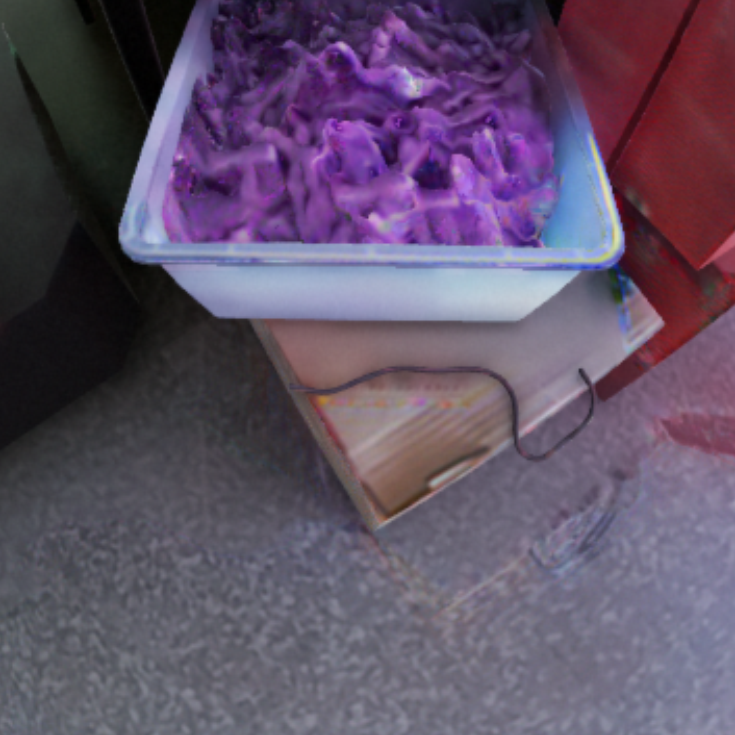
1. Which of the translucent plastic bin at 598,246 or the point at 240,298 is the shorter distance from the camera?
The translucent plastic bin at 598,246.
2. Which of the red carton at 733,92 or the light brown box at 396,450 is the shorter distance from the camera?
The red carton.
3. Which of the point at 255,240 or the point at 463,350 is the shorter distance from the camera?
The point at 255,240.
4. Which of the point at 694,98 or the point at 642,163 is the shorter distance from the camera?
The point at 694,98.
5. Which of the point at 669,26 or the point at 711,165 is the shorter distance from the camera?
The point at 669,26.
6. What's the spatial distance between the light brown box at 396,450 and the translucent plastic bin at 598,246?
19.7 cm.
